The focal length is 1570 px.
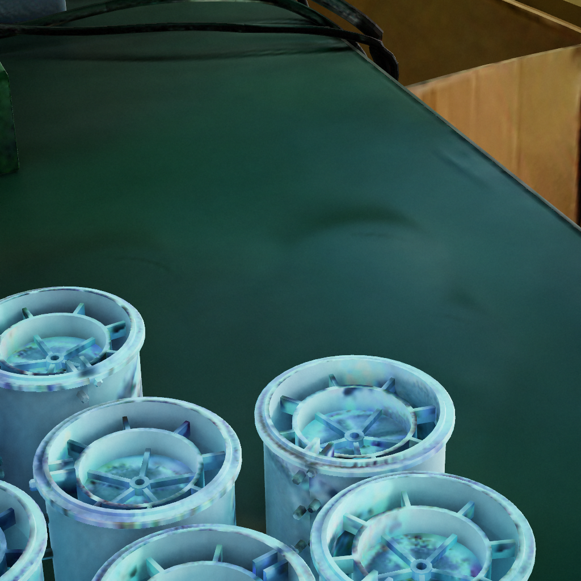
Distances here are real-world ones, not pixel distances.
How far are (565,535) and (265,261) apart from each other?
190 millimetres

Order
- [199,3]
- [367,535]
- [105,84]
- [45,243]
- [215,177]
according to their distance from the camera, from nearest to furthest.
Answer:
1. [367,535]
2. [45,243]
3. [215,177]
4. [105,84]
5. [199,3]

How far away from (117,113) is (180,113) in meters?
0.030

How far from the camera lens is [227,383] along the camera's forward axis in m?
0.540

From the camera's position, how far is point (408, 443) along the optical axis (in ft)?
1.400

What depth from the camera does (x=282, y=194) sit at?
2.162 feet

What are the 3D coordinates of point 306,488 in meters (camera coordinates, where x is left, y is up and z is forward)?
(-0.004, -0.053, 0.420)

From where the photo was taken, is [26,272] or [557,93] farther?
[557,93]

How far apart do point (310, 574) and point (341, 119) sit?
377 mm

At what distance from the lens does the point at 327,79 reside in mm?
761

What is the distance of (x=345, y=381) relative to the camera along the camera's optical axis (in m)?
0.456

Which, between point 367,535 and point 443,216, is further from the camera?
point 443,216

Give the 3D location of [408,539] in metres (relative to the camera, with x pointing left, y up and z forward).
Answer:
(-0.030, -0.064, 0.402)

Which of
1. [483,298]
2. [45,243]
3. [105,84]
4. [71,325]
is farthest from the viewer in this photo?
[105,84]

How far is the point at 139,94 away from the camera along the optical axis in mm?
749

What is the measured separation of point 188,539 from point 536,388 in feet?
0.604

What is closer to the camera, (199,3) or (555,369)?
(555,369)

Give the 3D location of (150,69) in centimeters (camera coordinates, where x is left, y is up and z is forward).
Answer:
(6.9, 10.9, 77.5)

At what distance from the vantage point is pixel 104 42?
2.645ft

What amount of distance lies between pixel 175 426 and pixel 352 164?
0.268 metres

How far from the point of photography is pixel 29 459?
462 mm

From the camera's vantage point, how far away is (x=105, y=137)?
0.710m

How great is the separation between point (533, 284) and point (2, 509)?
10.11 inches
